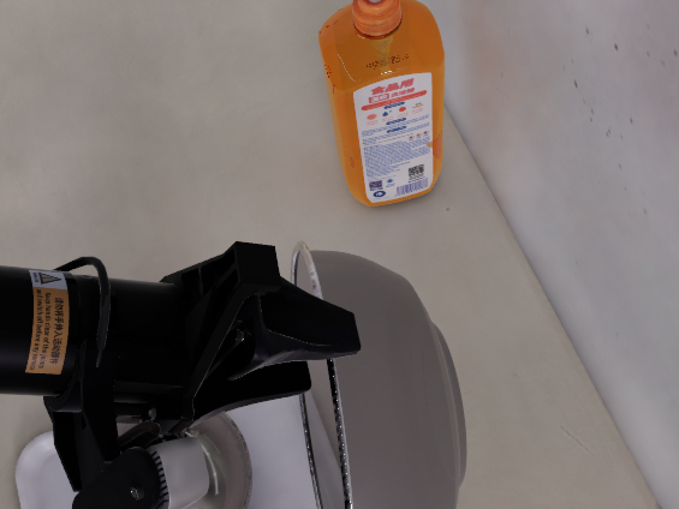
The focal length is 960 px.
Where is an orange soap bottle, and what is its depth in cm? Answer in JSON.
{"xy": [388, 155], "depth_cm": 81.7}
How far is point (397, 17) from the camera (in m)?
0.702
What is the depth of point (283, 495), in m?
0.780
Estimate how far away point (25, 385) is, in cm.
40.9
